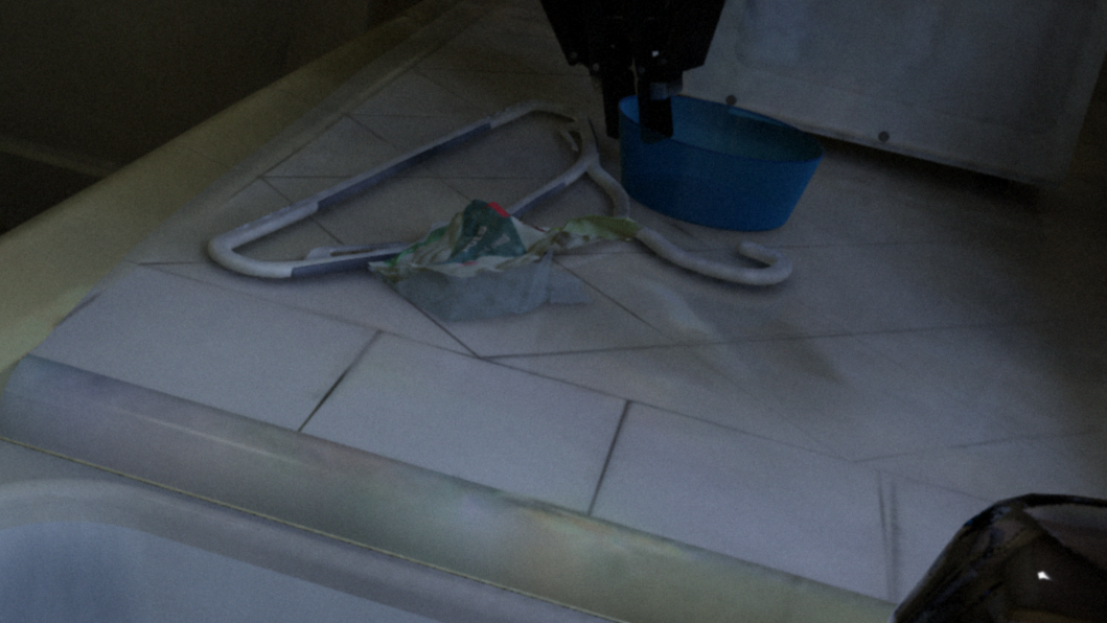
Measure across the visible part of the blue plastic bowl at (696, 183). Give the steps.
Physical size ≈ 10.5 cm
Edges: (619, 141), (805, 188)
Size in the image = √((805 - 619)² + (188 - 141)²) = 192 px
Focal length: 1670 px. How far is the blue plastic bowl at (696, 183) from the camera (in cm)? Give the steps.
Distance from the camera = focal length · physical size / size in the image = 1670 · 10.5 / 192 = 91.3 cm
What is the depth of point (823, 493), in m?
0.630
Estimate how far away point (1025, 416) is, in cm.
74.6
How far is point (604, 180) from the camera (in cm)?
94.8
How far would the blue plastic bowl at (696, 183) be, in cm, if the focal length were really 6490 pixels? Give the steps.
Distance from the camera = focal length · physical size / size in the image = 6490 · 10.5 / 192 = 354.9 cm
